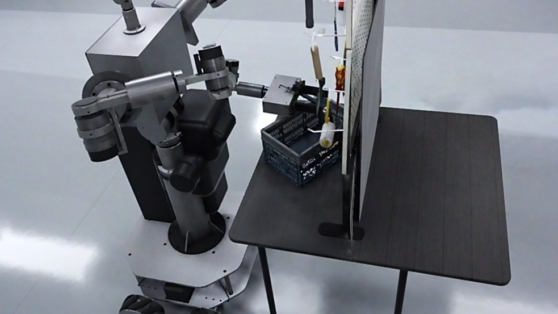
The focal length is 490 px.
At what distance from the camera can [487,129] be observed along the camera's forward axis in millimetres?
1856

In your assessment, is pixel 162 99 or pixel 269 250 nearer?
pixel 162 99

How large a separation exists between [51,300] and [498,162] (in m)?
2.017

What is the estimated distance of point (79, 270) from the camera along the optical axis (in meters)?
2.406

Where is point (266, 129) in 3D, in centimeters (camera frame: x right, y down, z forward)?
(-4.4, -9.5, 172.6)

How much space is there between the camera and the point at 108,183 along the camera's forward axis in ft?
9.330

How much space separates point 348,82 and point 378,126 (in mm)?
788

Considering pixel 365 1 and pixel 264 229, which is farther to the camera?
pixel 264 229

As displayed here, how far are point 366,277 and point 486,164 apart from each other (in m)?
0.799

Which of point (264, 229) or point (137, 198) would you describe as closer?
point (264, 229)

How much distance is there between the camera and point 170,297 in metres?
2.049

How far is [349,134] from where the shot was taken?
1.282m

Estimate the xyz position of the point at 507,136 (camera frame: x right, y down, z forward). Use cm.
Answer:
(130.4, -11.7, 283.8)

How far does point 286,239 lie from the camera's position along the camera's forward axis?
1.560 m

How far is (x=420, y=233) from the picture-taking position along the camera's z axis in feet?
5.024

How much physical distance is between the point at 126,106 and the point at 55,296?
137.6 cm

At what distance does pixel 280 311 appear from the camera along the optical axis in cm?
215.2
